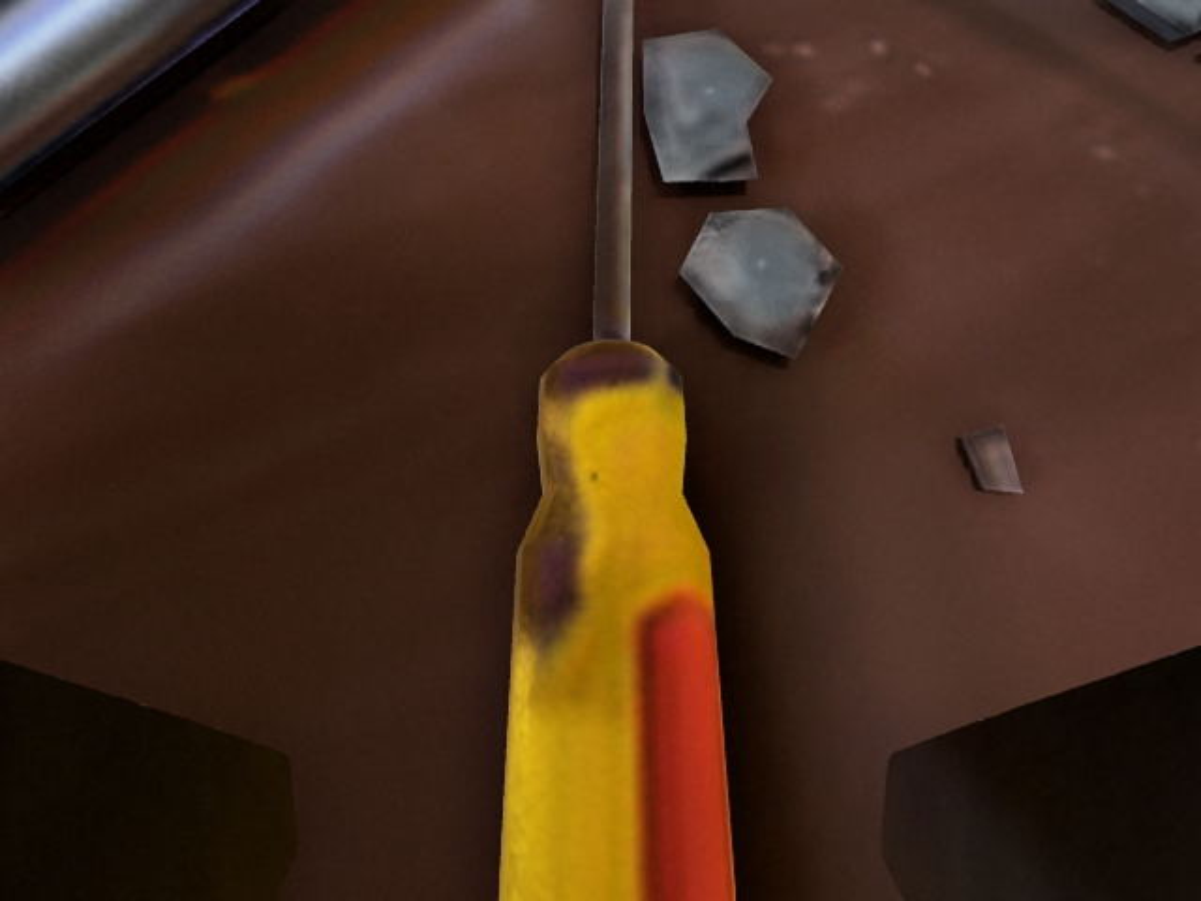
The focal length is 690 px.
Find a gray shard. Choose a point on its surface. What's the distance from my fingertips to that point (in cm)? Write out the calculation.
Where the fingertips would meet: pixel (589, 798), depth ≈ 7.0 cm
Gray shard: pixel (678, 83), depth ≈ 13.3 cm
Ahead = object depth − fingertip depth = 13.3 − 7.0 = 6.3 cm
Right of the fingertips ≈ 1.6 cm
Down from the fingertips ≈ -10.6 cm
Straight-line distance = √(ahead² + right² + down²) = √(6.3² + 1.6² + (-10.6)²) = 12.4 cm
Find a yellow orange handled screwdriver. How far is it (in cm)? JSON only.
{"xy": [599, 793], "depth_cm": 7.8}
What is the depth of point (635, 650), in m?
0.08
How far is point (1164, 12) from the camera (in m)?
0.14
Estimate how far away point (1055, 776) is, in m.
0.04
